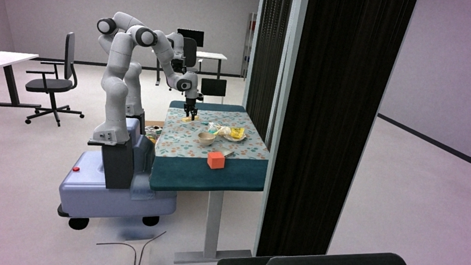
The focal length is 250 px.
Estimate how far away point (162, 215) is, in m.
1.841
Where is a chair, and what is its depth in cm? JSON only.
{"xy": [220, 85], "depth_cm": 309.6}
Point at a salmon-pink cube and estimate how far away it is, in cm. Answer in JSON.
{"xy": [213, 160], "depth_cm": 139.7}
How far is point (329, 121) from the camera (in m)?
1.214
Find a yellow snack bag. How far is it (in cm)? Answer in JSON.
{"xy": [238, 132], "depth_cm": 182.9}
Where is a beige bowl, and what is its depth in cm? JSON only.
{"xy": [205, 135], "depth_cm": 173.4}
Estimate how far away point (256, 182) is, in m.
1.349
